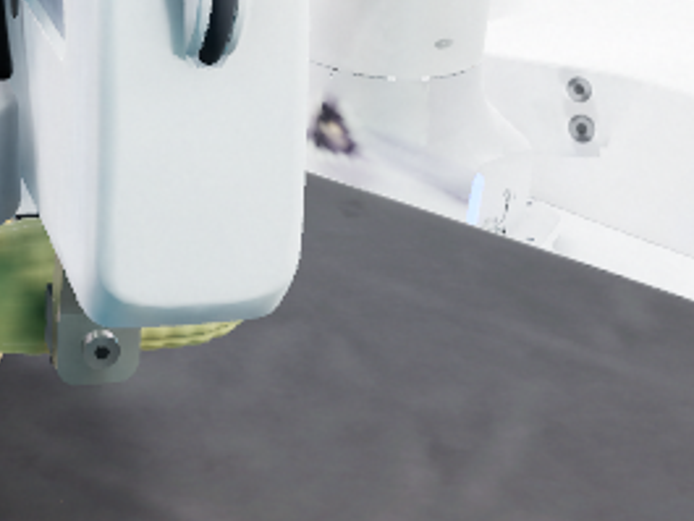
If you stretched a string from the spot at pixel (333, 40) straight to the spot at pixel (661, 488), how long would it be in centimeters? Leave out the unit.

40.3

What's nearer the camera in this picture, the spot at pixel (77, 409) or the spot at pixel (333, 40)?

spot at pixel (77, 409)

Find the distance between the spot at pixel (430, 467) and the camera. Give it in centimeters. Leave out the unit.

56.8

What depth does the camera see the spot at pixel (462, 234) at in centimeters? Leave out the unit.

74.5

How much distance separates the camera from the spot at pixel (32, 488) in centimeters? Leave out the unit.

53.1

How much distance separates the camera from the spot at pixel (284, 414) in centimeters? Leave out the unit.

58.9

Find the distance between the spot at pixel (661, 488) and the camera. Give it in centimeters. Leave out the unit.

57.2

